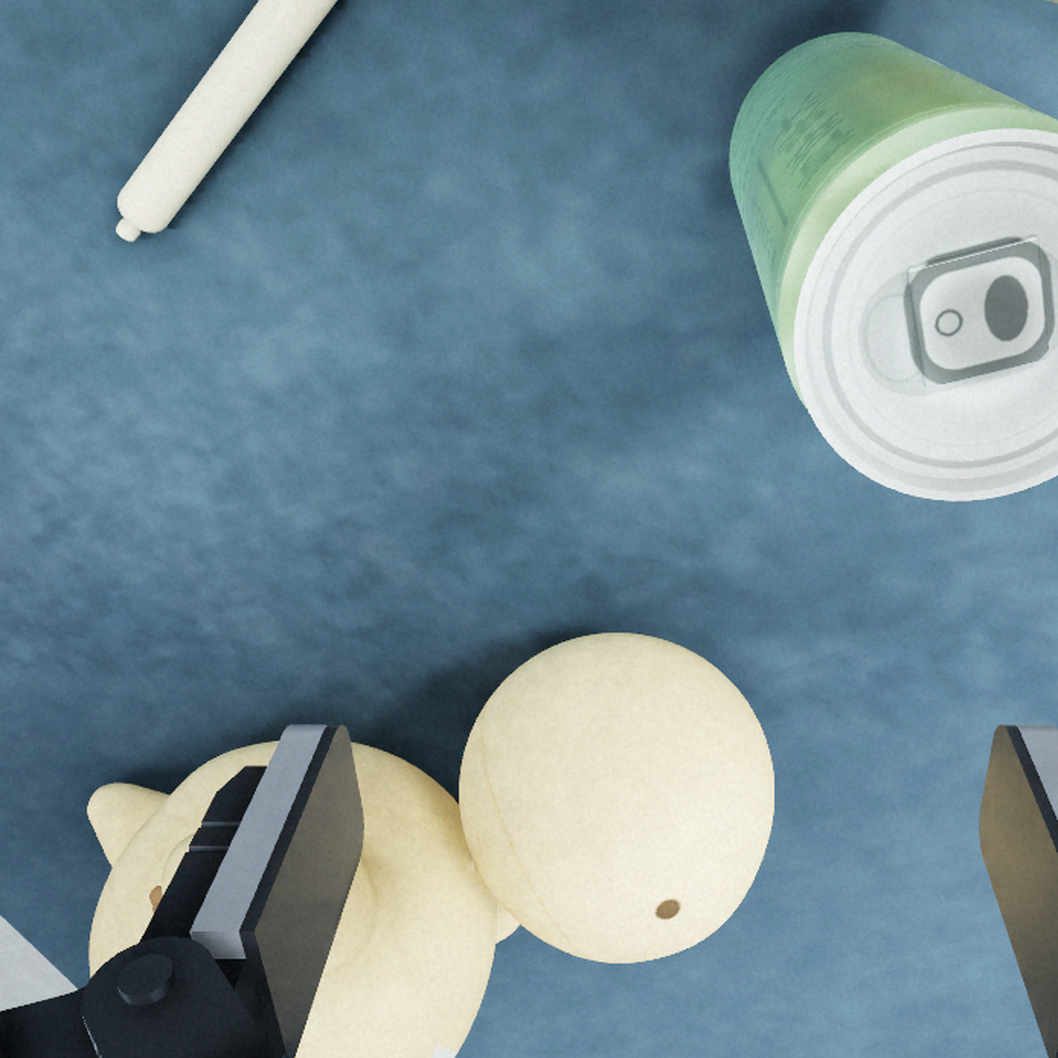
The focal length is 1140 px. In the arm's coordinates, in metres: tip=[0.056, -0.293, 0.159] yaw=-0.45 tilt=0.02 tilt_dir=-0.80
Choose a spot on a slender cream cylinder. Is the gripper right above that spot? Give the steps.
Slender cream cylinder: pixel (275, 48)
Where the gripper would land: (660, 338)
Error right in the image: about -0.087 m
Error up in the image: about 0.074 m
Image right, in the arm's axes = (cos(yaw), sin(yaw)) = (cos(-0.45), sin(-0.45)) = (0.900, -0.435)
Image up, in the arm's axes = (-sin(yaw), cos(yaw)) = (0.435, 0.900)
Move = error right * image right + error up * image up = -0.087 * (0.900, -0.435) + 0.074 * (0.435, 0.900) = (-0.046, 0.104) m
Target = tip + move = (0.056, -0.293) + (-0.046, 0.104) = (0.010, -0.189) m
Length of the move = sqrt((-0.046)^2 + 0.104^2) = 0.114 m
Lined up (within 0.02 m)? 0.114 >= 0.02, so no
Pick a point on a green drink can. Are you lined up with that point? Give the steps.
Green drink can: pixel (920, 243)
Where the gripper would land: (660, 338)
Error right in the image: about 0.035 m
Error up in the image: about 0.061 m
Image right, in the arm's axes = (cos(yaw), sin(yaw)) = (cos(-0.45), sin(-0.45)) = (0.900, -0.435)
Image up, in the arm's axes = (-sin(yaw), cos(yaw)) = (0.435, 0.900)
Move = error right * image right + error up * image up = 0.035 * (0.900, -0.435) + 0.061 * (0.435, 0.900) = (0.058, 0.040) m
Target = tip + move = (0.056, -0.293) + (0.058, 0.040) = (0.114, -0.253) m
Length of the move = sqrt(0.058^2 + 0.040^2) = 0.070 m
Lined up (within 0.02 m)? 0.070 >= 0.02, so no
